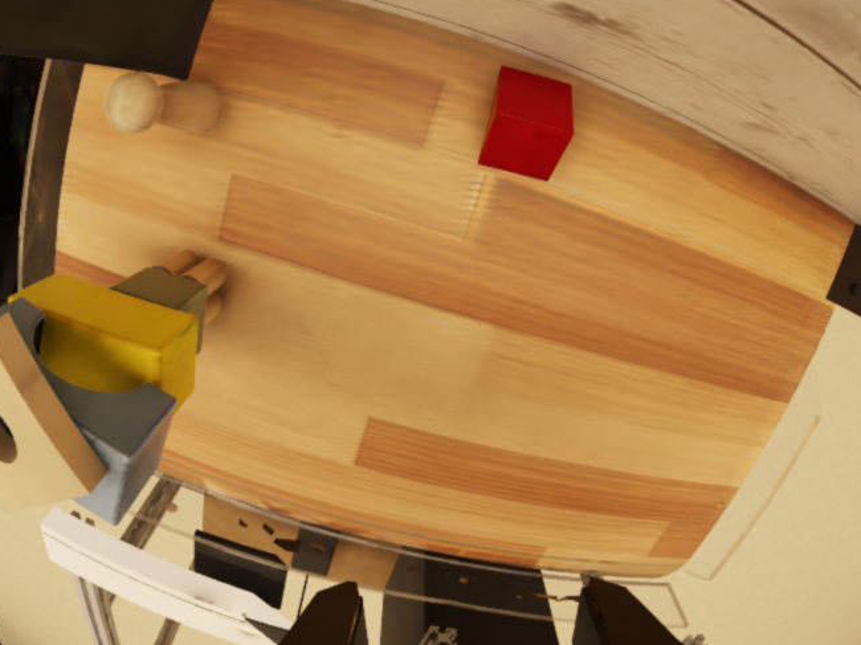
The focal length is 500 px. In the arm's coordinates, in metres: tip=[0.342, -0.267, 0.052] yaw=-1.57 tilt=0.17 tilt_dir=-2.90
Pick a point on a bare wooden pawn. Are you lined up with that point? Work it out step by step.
Bare wooden pawn: pixel (137, 93)
Going straight down, the gripper lands at: (452, 399)
Gap right in the image ≈ -0.098 m
Gap up in the image ≈ 0.132 m
Image right, in the arm's axes = (cos(yaw), sin(yaw)) = (cos(-1.57), sin(-1.57)) = (0.001, -1.000)
Image up, in the arm's axes = (-sin(yaw), cos(yaw)) = (1.000, 0.001)
Move = gap right · image right + gap up · image up = -0.098 · (0.001, -1.000) + 0.132 · (1.000, 0.001) = (0.132, 0.098) m
New position = tip + move = (0.342, -0.267) + (0.132, 0.098) = (0.474, -0.169) m
Length of the move = √(0.132² + 0.098²) = 0.164 m
Lined up (within 0.02 m)? 0.164 ≥ 0.02, so no
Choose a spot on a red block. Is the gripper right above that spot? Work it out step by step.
Red block: pixel (522, 145)
Going straight down, the gripper lands at: (452, 399)
Gap right in the image ≈ 0.025 m
Gap up in the image ≈ 0.111 m
Image right, in the arm's axes = (cos(yaw), sin(yaw)) = (cos(-1.57), sin(-1.57)) = (0.001, -1.000)
Image up, in the arm's axes = (-sin(yaw), cos(yaw)) = (1.000, 0.001)
Move = gap right · image right + gap up · image up = 0.025 · (0.001, -1.000) + 0.111 · (1.000, 0.001) = (0.111, -0.025) m
New position = tip + move = (0.342, -0.267) + (0.111, -0.025) = (0.453, -0.292) m
Length of the move = √(0.111² + (-0.025)²) = 0.114 m
Lined up (within 0.02 m)? 0.114 ≥ 0.02, so no
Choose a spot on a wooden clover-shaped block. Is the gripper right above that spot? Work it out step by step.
Wooden clover-shaped block: pixel (205, 276)
Going straight down, the gripper lands at: (452, 399)
Gap right in the image ≈ -0.097 m
Gap up in the image ≈ 0.064 m
Image right, in the arm's axes = (cos(yaw), sin(yaw)) = (cos(-1.57), sin(-1.57)) = (0.001, -1.000)
Image up, in the arm's axes = (-sin(yaw), cos(yaw)) = (1.000, 0.001)
Move = gap right · image right + gap up · image up = -0.097 · (0.001, -1.000) + 0.064 · (1.000, 0.001) = (0.064, 0.097) m
New position = tip + move = (0.342, -0.267) + (0.064, 0.097) = (0.406, -0.170) m
Length of the move = √(0.064² + 0.097²) = 0.116 m
Lined up (within 0.02 m)? 0.116 ≥ 0.02, so no
